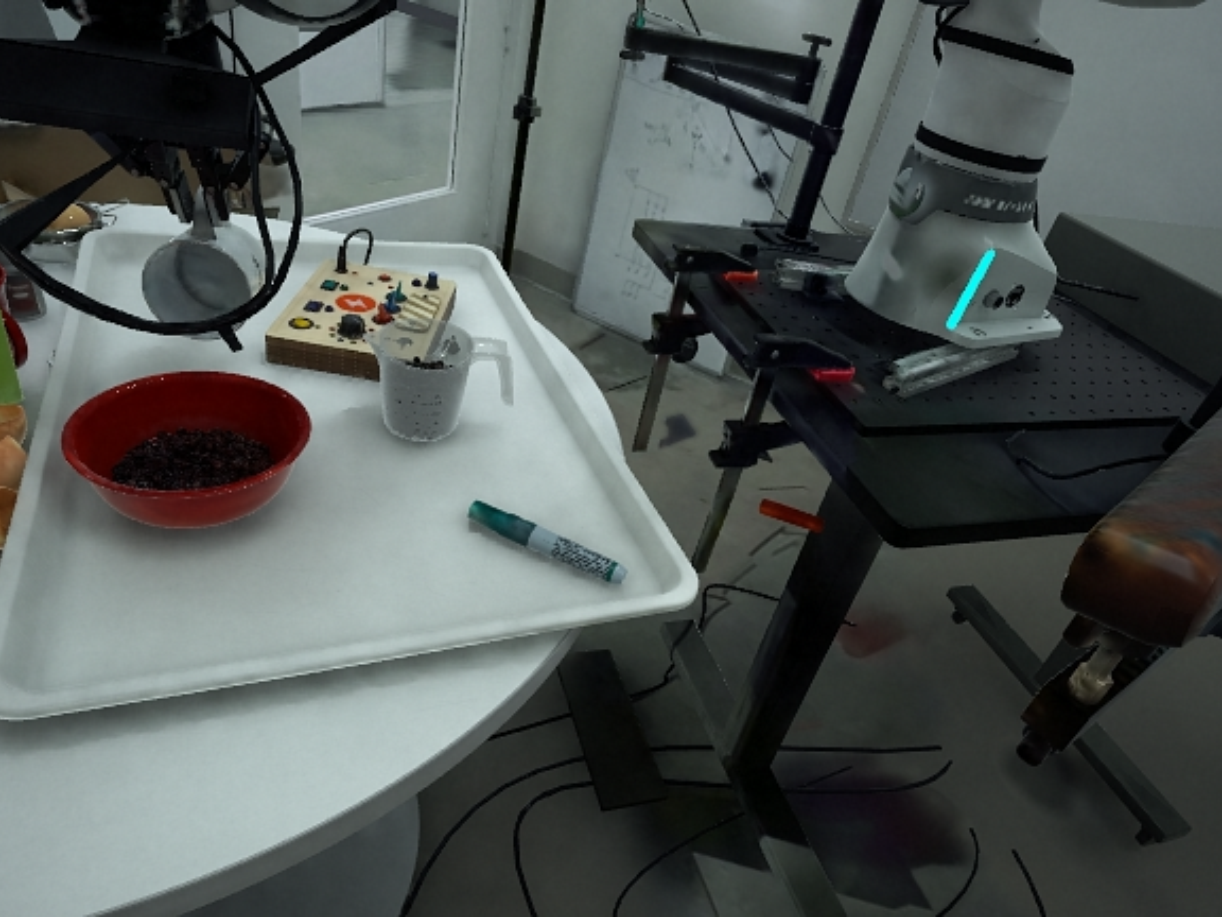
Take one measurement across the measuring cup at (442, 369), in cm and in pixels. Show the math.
True size ~ 10.0 cm
Edges: (430, 318), (456, 425)
Size in the image = sqrt((456 - 430)**2 + (425 - 318)**2) = 110 px
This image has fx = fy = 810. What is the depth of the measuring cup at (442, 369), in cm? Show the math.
Depth = focal length * true size / size in the image = 810 * 10.0 / 110 = 73.6 cm
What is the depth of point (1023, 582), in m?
1.975
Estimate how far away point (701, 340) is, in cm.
247.9
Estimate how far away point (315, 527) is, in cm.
61.9
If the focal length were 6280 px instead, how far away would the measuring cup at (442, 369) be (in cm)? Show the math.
Depth = focal length * true size / size in the image = 6280 * 10.0 / 110 = 570.9 cm
